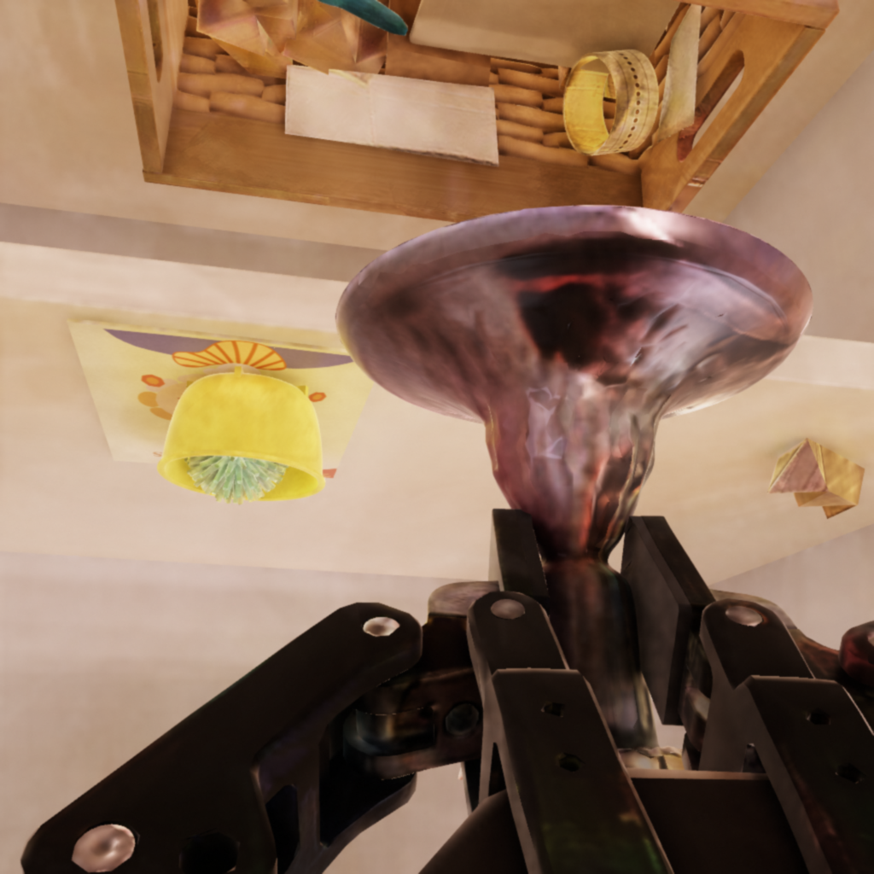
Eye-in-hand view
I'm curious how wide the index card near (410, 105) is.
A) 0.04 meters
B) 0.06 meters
A)
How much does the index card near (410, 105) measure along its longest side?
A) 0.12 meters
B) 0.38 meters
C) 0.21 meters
A)
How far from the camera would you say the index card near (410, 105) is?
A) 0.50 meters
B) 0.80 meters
A)
